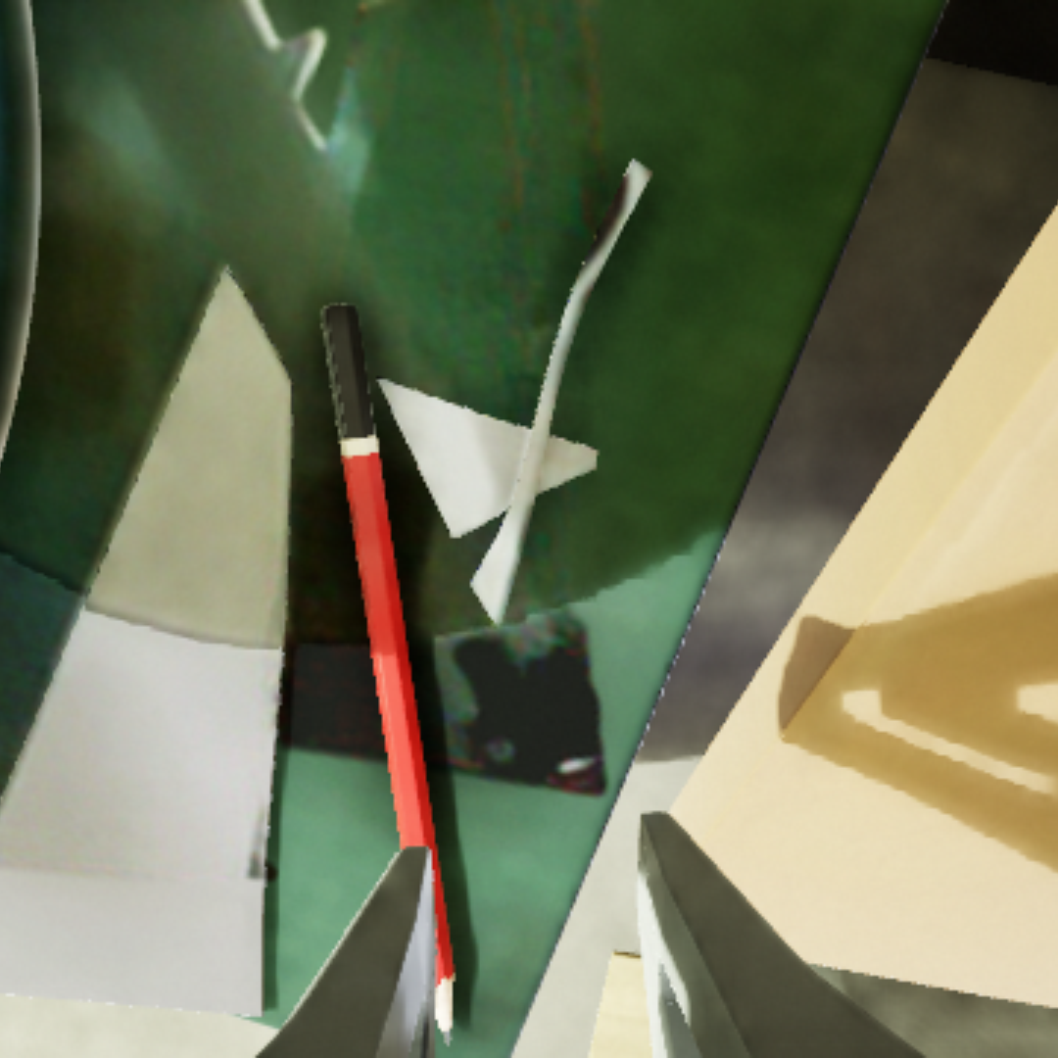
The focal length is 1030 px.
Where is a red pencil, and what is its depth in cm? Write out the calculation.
Position in the image: (395, 703)
Opposite edges: (338, 302), (445, 1039)
Size in the image = √((445 - 338)² + (1039 - 302)²) = 745 px
Actual size ≈ 15.1 cm
Distance from the camera = focal length × actual size / size in the image = 1030 × 15.1 / 745 = 20.9 cm
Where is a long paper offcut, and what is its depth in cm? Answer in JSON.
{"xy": [74, 880], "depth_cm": 21.0}
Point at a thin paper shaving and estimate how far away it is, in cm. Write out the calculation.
Position in the image: (504, 553)
Opposite edges: (484, 605), (634, 158)
Size in the image = √((634 - 484)² + (605 - 158)²) = 471 px
Actual size ≈ 8.6 cm
Distance from the camera = focal length × actual size / size in the image = 1030 × 8.6 / 471 = 18.8 cm
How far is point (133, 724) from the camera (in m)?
0.20
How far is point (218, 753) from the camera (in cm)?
20.6
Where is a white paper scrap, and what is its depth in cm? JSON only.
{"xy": [471, 445], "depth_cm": 19.6}
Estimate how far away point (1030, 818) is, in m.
0.17
